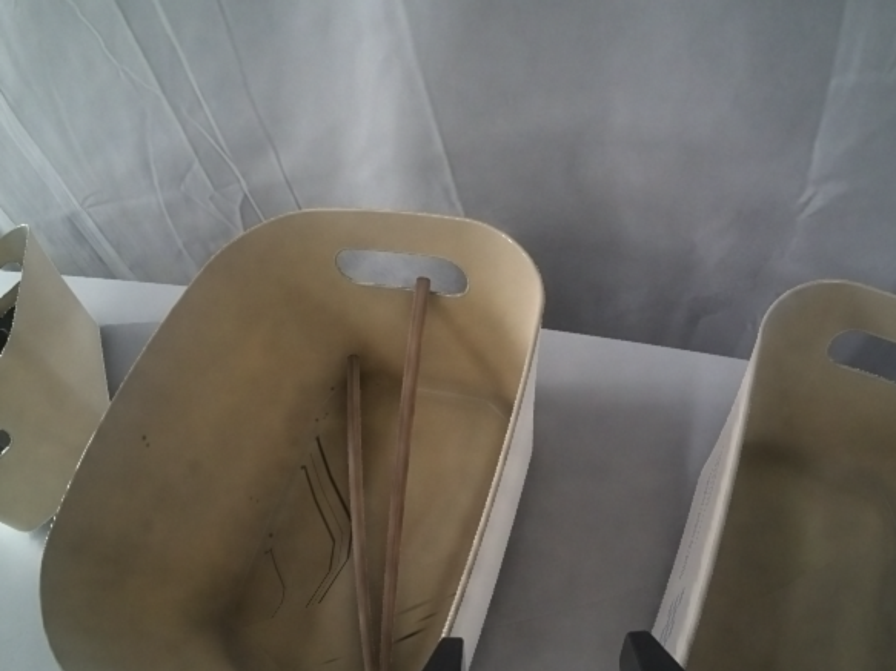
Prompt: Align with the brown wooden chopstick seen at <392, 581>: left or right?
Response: left

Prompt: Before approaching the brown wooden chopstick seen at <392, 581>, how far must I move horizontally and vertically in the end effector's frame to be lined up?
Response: left by 2.4 inches / down by 4.1 inches

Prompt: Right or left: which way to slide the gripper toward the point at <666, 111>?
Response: right

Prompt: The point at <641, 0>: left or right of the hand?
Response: right

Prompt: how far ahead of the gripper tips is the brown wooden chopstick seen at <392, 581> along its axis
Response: 4.8 inches

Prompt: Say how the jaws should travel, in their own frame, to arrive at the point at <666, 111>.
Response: right by 3.7 inches / up by 5.1 inches / forward by 9.6 inches

